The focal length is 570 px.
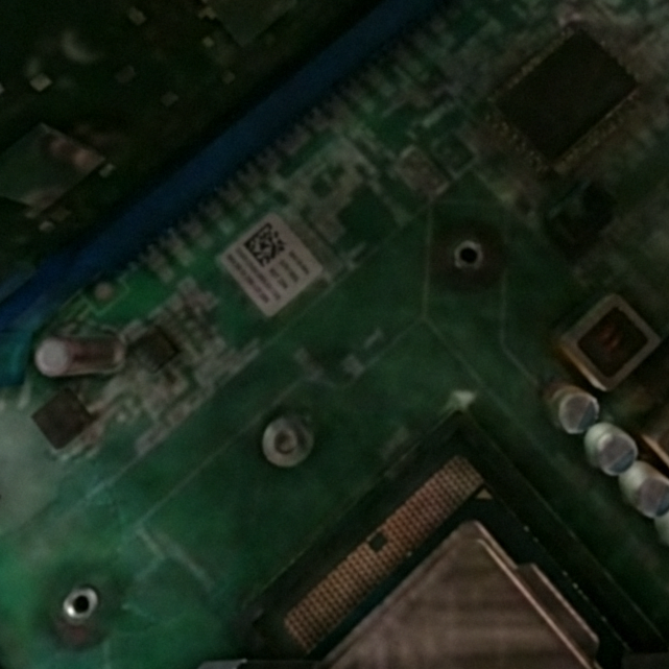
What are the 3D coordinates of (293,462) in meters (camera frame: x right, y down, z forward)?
(-0.004, 0.017, 0.087)

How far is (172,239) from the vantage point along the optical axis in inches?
3.85

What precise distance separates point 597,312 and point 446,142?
0.04 m

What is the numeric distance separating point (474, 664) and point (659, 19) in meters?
0.10

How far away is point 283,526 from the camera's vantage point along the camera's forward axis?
93 millimetres

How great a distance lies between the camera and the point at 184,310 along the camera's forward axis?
9.7 centimetres

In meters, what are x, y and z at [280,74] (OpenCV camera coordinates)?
(-0.007, -0.038, 0.081)

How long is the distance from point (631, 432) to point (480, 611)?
0.106 ft

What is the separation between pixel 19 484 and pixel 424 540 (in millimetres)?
61

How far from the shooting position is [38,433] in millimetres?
102

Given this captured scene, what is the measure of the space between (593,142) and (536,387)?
4.0cm

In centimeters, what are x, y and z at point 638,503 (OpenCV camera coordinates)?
(4.1, 2.2, 7.3)

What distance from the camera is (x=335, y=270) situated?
91 mm

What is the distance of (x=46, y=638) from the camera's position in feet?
0.33

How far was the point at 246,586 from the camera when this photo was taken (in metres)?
0.10

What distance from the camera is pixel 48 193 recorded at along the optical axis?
0.241 ft

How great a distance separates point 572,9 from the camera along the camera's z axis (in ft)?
0.27

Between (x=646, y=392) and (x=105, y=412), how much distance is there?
0.269 feet
